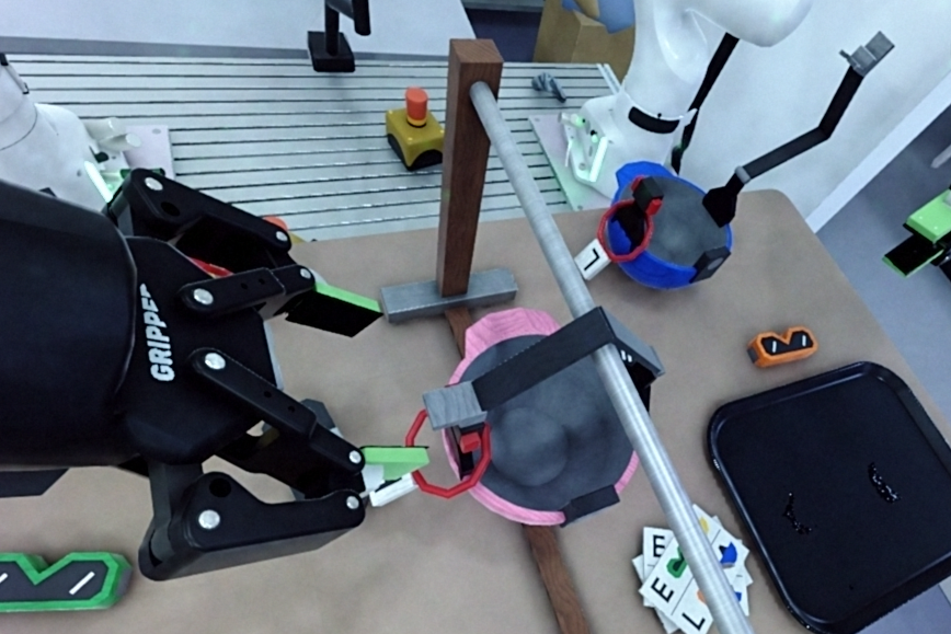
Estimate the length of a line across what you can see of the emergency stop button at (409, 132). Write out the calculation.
Physical size ≈ 9.3 cm
Endpoints: (387, 143), (437, 120)
Apparent size = √((437 − 387)² + (143 − 120)²) = 55 px
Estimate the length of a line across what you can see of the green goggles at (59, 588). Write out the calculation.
Physical size ≈ 3.5 cm
Endpoints: (59, 560), (59, 609)
Apparent size = 609 − 560 = 49 px
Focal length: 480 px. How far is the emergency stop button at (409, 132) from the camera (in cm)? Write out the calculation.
Distance from the camera = focal length × physical size ÷ apparent size = 480 × 9.3 ÷ 55 = 81.2 cm
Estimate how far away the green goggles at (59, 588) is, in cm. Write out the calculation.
Distance from the camera = focal length × physical size ÷ apparent size = 480 × 3.5 ÷ 49 = 34.3 cm
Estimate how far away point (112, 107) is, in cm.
69.9
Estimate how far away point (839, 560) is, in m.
0.53
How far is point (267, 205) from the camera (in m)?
0.69
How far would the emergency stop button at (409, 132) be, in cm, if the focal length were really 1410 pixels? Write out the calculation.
Distance from the camera = focal length × physical size ÷ apparent size = 1410 × 9.3 ÷ 55 = 238.4 cm
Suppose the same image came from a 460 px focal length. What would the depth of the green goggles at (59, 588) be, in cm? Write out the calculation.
Distance from the camera = focal length × physical size ÷ apparent size = 460 × 3.5 ÷ 49 = 32.9 cm
